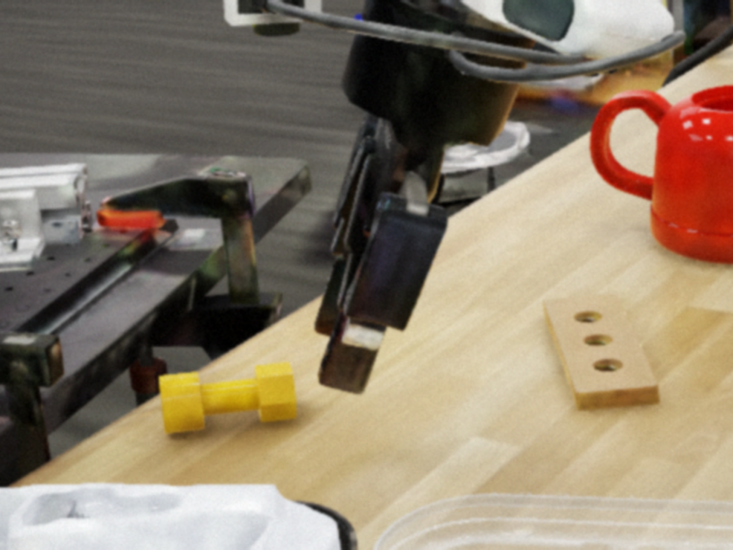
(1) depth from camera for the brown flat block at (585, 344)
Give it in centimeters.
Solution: about 82.0 cm
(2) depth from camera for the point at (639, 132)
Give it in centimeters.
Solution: about 119.1 cm
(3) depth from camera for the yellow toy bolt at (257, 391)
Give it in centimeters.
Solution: about 78.5 cm
